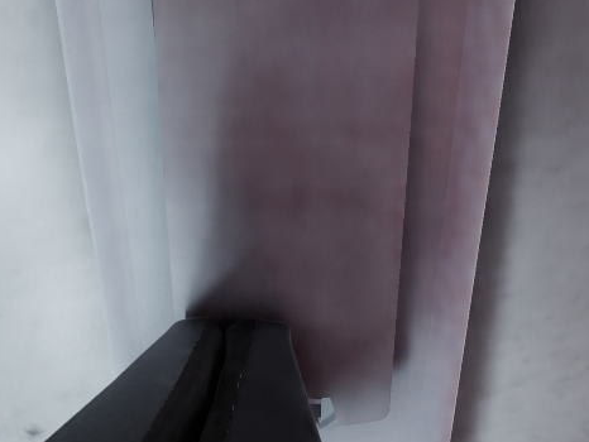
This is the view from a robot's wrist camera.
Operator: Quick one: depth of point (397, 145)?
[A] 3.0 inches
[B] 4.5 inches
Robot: [A]
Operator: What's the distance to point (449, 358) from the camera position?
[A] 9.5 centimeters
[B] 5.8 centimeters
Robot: [A]
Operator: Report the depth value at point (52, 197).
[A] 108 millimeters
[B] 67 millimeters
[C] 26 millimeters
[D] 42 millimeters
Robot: [A]
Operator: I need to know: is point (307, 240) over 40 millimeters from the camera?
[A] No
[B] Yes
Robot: [B]
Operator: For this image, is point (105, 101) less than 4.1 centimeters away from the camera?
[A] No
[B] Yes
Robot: [A]
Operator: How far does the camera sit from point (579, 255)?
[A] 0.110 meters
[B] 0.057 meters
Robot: [A]
